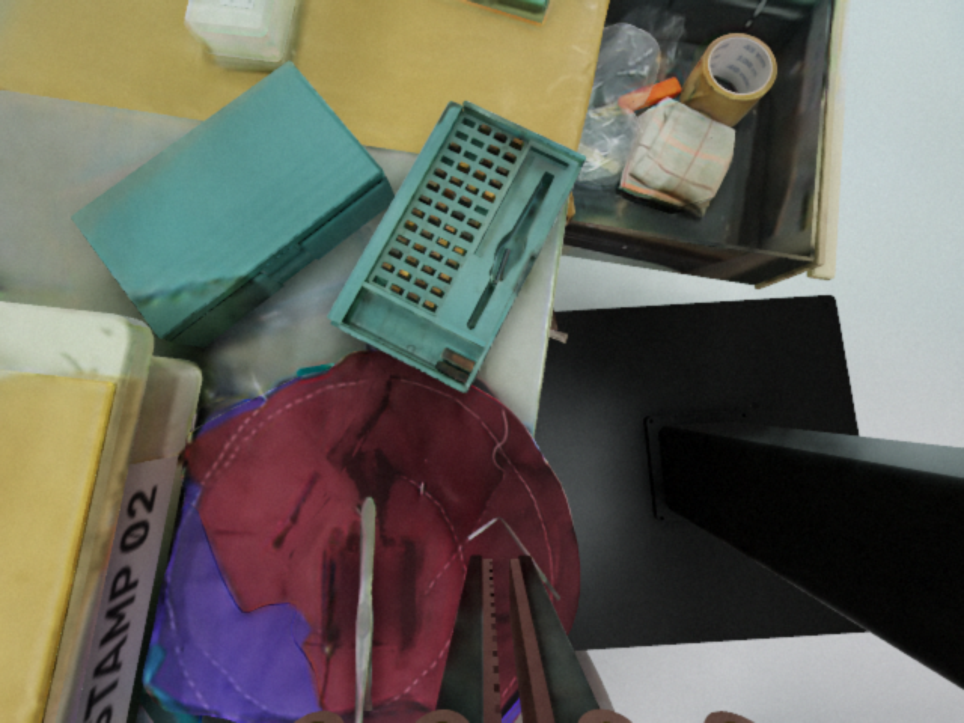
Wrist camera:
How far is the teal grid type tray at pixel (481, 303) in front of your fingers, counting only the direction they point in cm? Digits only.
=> 3.7
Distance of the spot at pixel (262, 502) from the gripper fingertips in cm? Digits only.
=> 10.8
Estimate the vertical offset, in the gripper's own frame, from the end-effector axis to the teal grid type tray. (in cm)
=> up: 10.5
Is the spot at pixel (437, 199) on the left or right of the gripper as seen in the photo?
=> left
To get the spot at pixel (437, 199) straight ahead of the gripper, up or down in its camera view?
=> up
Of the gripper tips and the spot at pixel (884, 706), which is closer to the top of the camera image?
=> the gripper tips
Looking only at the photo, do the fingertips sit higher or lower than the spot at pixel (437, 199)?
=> lower
